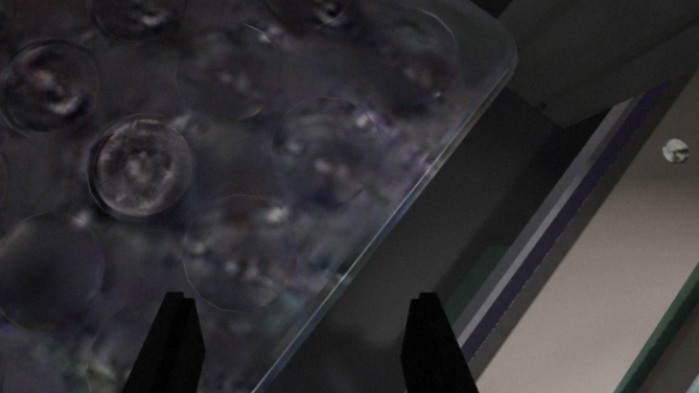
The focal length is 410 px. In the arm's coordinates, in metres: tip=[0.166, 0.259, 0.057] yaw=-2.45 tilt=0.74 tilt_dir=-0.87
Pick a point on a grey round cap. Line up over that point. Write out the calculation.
Grey round cap: at (145, 180)
Going straight down, the gripper lands at: (304, 294)
Gap right in the image ≈ -0.072 m
Gap up in the image ≈ 0.049 m
Image right, in the arm's axes = (cos(yaw), sin(yaw)) = (cos(-2.45), sin(-2.45)) = (-0.770, -0.638)
Image up, in the arm's axes = (-sin(yaw), cos(yaw)) = (0.638, -0.770)
Move = gap right · image right + gap up · image up = -0.072 · (-0.770, -0.638) + 0.049 · (0.638, -0.770) = (0.087, 0.008) m
Goal = tip + move = (0.166, 0.259) + (0.087, 0.008) = (0.253, 0.267) m
Distance to move = √(0.087² + 0.008²) = 0.087 m
Lined up to begin with (within 0.02 m)? 0.087 ≥ 0.02, so no
